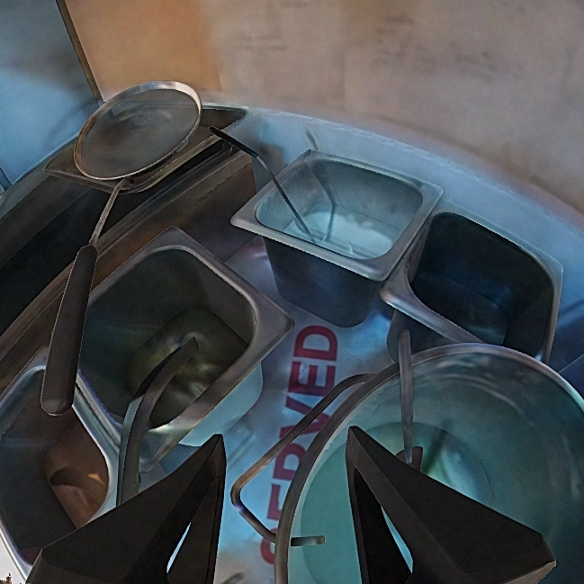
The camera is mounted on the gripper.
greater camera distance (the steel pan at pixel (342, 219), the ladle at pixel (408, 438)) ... The steel pan.
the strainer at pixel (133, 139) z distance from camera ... 15.1 inches.
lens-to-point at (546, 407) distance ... 6.5 inches.
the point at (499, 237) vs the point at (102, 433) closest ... The point at (102, 433).
